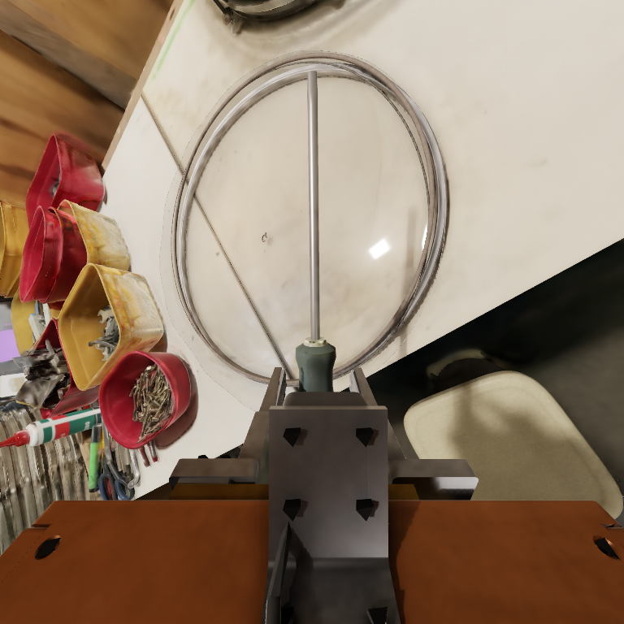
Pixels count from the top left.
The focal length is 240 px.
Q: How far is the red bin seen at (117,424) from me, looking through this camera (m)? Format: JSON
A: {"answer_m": 0.45}
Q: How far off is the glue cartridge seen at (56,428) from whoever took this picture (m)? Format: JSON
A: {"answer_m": 0.51}
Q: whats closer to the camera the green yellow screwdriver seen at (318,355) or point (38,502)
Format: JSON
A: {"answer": "green yellow screwdriver seen at (318,355)"}
